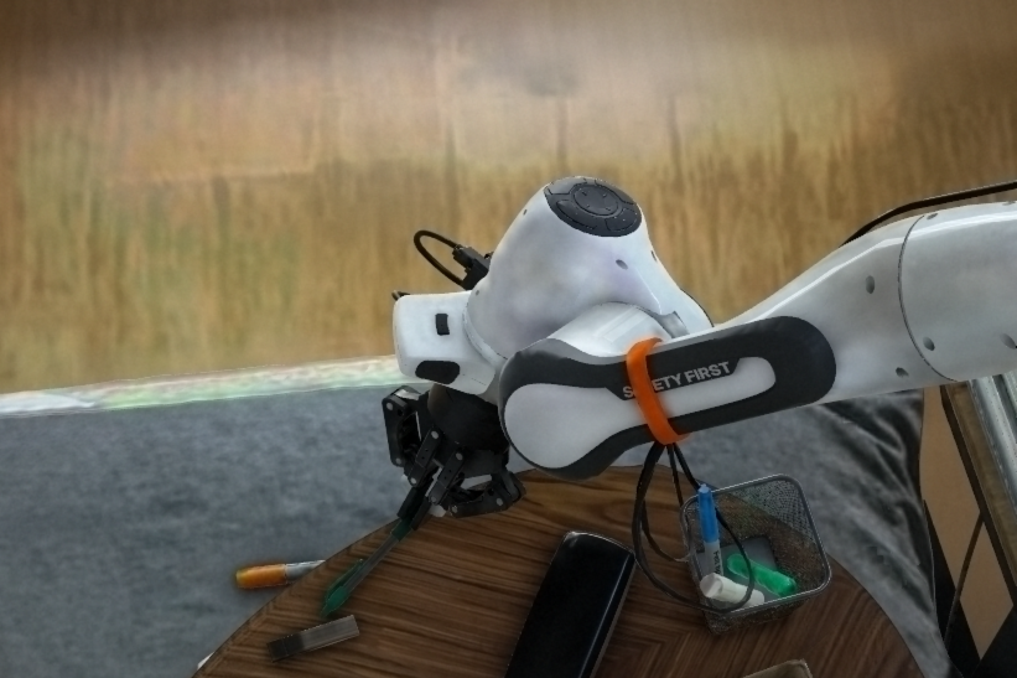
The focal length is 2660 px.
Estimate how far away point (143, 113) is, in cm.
333.9
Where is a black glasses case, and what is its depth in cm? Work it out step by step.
Pixel: (572, 658)
Endpoints: (529, 614), (607, 645)
Span in pixels = √((607 - 529)² + (645 - 614)²) = 84 px
Real span ≈ 6.5 cm
Depth = focal length · real span / span in pixels = 2660 · 6.5 / 84 = 205.8 cm
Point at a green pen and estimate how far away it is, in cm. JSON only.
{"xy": [348, 585], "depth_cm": 208.7}
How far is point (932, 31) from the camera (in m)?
3.341
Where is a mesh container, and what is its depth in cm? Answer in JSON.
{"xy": [769, 612], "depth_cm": 203.7}
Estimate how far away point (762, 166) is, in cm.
328.4
